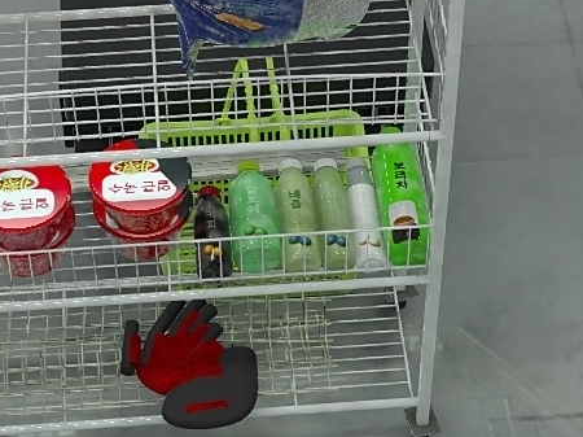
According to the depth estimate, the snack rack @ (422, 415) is 265 cm from the camera.
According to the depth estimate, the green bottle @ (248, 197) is 245 cm from the camera.
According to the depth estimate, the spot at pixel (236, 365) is 263 cm from the camera.
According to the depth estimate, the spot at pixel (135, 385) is 279 cm from the camera.
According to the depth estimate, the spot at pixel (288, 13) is 213 cm from the camera.
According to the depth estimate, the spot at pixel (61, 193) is 236 cm from the camera.
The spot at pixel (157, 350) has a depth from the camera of 264 cm.
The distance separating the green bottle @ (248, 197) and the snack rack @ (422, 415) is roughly 44 cm.
